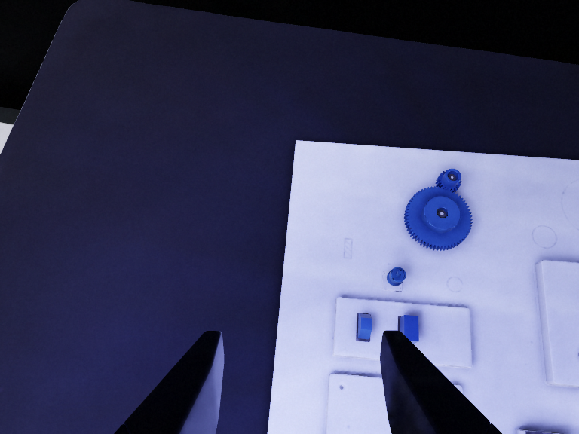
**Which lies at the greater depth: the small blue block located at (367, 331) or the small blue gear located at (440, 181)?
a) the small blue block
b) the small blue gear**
b)

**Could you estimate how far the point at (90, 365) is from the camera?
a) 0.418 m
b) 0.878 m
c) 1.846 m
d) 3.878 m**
a)

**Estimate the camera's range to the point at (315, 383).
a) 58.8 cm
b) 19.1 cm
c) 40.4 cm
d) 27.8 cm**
c)

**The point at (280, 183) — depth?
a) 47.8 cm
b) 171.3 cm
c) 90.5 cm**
a)

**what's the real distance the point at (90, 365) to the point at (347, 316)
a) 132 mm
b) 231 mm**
b)

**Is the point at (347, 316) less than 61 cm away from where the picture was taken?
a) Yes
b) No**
a)

